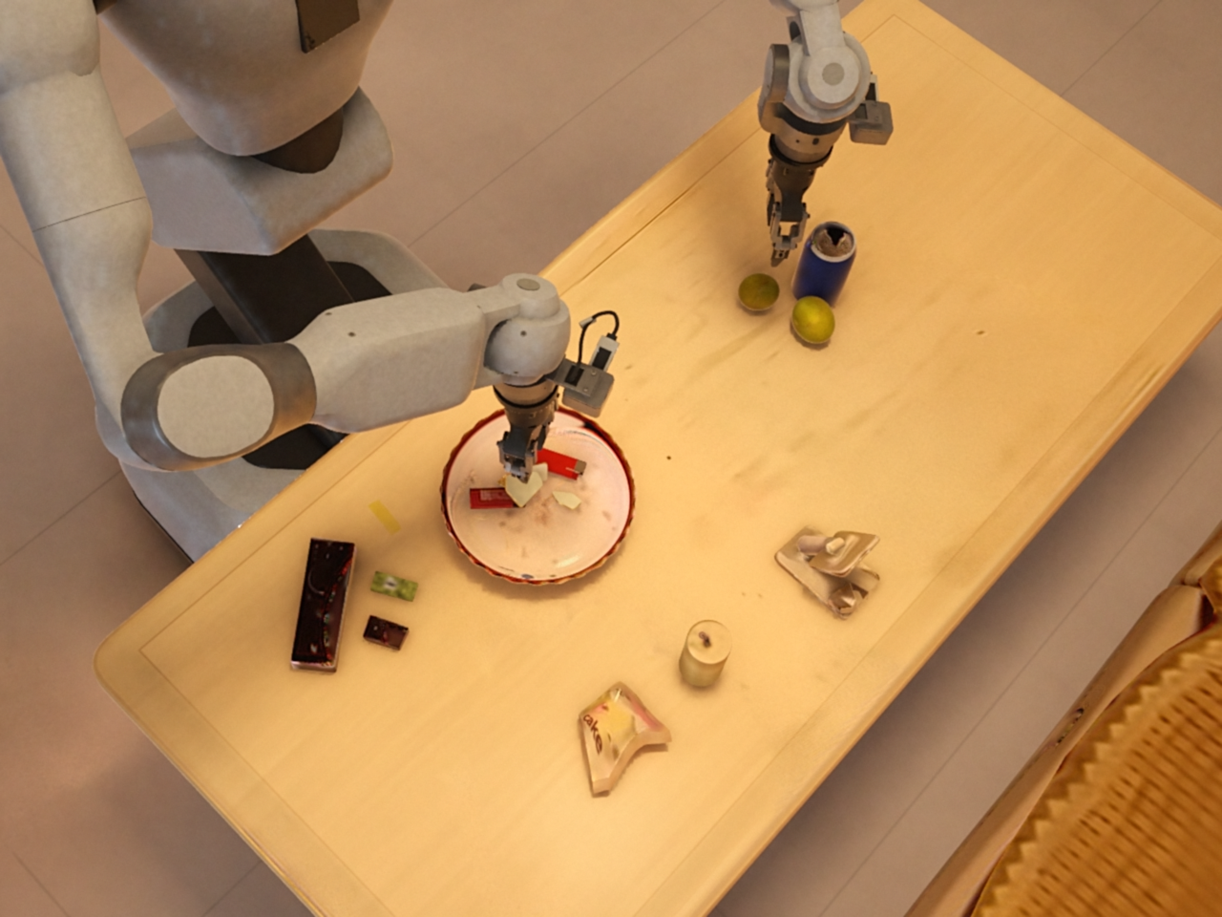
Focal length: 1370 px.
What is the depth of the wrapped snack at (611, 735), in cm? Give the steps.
True size ≈ 7.3 cm
Endpoints: (588, 705), (629, 758)
Size in the image = sqrt((629 - 588)^2 + (758 - 705)^2) = 67 px
Distance = focal length * true size / size in the image = 1370 * 7.3 / 67 = 149.3 cm
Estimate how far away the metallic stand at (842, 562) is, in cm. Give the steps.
True size ≈ 10.9 cm
Endpoints: (802, 528), (872, 589)
Size in the image = sqrt((872 - 802)^2 + (589 - 528)^2) = 93 px
Distance = focal length * true size / size in the image = 1370 * 10.9 / 93 = 160.6 cm
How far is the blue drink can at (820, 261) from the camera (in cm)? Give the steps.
True size ≈ 6.5 cm
Endpoints: (800, 255), (849, 271)
Size in the image = sqrt((849 - 800)^2 + (271 - 255)^2) = 52 px
Distance = focal length * true size / size in the image = 1370 * 6.5 / 52 = 171.2 cm
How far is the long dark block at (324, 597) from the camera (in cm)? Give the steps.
True size ≈ 15.4 cm
Endpoints: (312, 670), (334, 539)
Size in the image = sqrt((334 - 312)^2 + (670 - 539)^2) = 133 px
Distance = focal length * true size / size in the image = 1370 * 15.4 / 133 = 158.6 cm
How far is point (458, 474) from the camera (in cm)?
161.0
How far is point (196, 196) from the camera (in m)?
1.450
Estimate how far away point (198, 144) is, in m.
1.343
